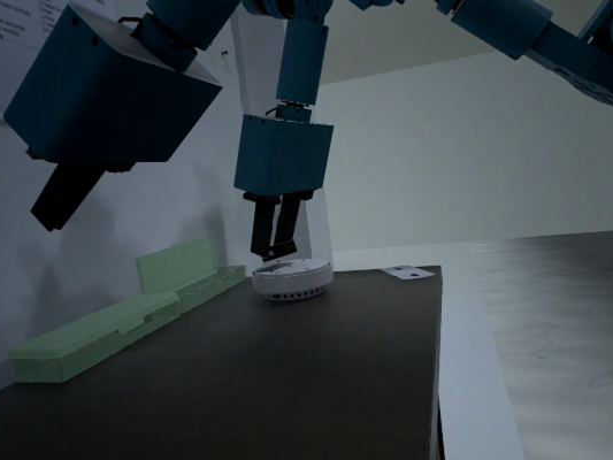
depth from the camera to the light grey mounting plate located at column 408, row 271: 64 cm
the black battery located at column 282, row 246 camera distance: 59 cm
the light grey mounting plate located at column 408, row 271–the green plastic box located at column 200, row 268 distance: 30 cm
